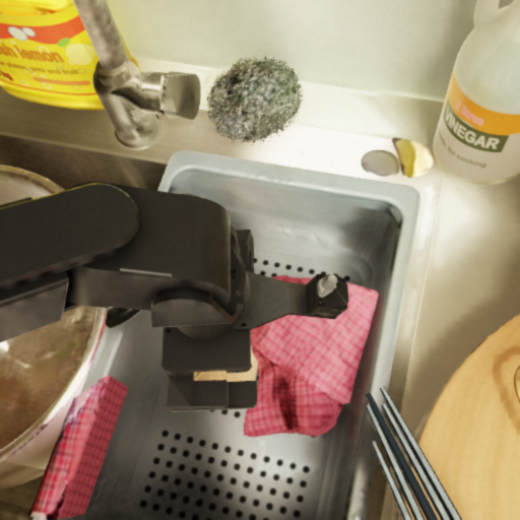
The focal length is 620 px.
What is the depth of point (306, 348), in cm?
57.1
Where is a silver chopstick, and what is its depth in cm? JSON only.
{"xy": [385, 467], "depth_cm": 39.5}
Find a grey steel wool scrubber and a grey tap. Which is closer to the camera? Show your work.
Grey steel wool scrubber: pixel (272, 92), depth ≈ 57.6 cm
Grey tap: pixel (103, 36), depth ≈ 50.2 cm
Comparison: 50.2 < 57.6
Closer: grey tap
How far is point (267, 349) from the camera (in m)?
0.579
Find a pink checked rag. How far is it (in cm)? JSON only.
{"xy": [86, 456], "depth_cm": 49.4}
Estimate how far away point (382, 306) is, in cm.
51.9
